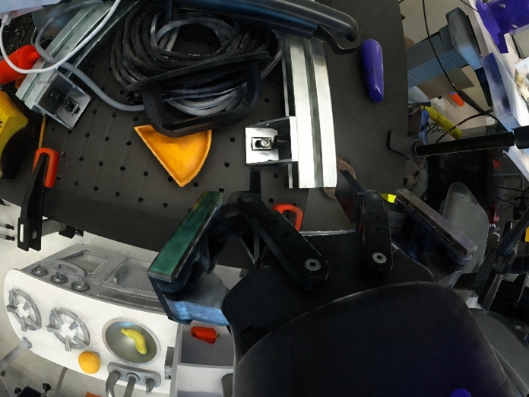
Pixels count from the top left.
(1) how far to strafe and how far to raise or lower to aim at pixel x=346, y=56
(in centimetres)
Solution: 9.3cm to the right and 10.7cm up.
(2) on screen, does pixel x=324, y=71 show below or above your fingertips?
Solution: Above.
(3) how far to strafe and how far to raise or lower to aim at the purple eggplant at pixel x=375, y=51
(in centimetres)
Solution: 13.1cm to the right and 12.0cm up.
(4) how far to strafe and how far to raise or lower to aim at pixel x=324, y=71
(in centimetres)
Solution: 3.7cm to the right and 8.0cm up.
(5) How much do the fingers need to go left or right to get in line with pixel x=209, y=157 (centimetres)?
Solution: 7.7cm to the left.
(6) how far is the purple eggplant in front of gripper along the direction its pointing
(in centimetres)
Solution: Approx. 15.7cm.
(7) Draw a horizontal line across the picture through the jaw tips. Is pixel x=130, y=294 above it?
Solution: No.
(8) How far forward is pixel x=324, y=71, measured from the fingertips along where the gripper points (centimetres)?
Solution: Approx. 8.2cm.
